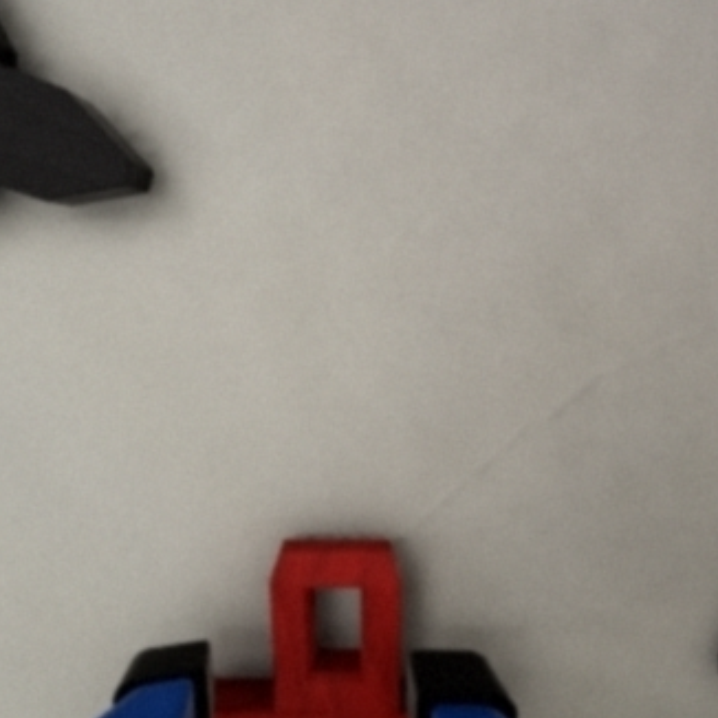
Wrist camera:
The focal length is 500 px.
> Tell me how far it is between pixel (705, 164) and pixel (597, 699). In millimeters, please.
88
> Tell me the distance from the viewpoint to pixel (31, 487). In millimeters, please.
80
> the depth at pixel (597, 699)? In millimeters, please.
85
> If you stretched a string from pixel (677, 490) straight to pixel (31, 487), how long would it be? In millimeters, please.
103
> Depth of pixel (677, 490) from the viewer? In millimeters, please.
78
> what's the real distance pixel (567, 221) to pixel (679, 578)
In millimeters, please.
61
